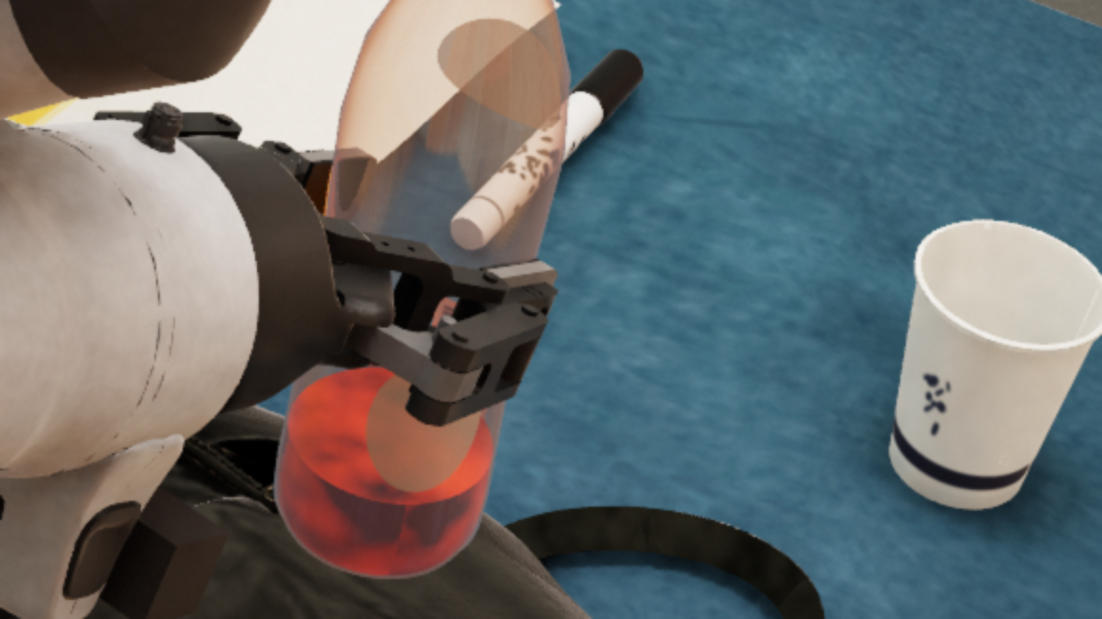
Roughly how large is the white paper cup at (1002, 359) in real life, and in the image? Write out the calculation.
Real span ≈ 10.7 cm
Edge pixels: (982, 508), (1021, 224)
Span in the image = √((1021 − 982)² + (508 − 224)²) = 287 px
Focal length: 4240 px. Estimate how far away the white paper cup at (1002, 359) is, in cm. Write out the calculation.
Depth = focal length × real span ÷ span in the image = 4240 × 10.7 ÷ 287 = 158.1 cm
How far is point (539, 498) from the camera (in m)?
1.55
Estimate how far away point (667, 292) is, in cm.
166.0
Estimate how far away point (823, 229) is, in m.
1.71
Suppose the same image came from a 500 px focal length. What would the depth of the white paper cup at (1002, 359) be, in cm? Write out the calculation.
Depth = focal length × real span ÷ span in the image = 500 × 10.7 ÷ 287 = 18.6 cm
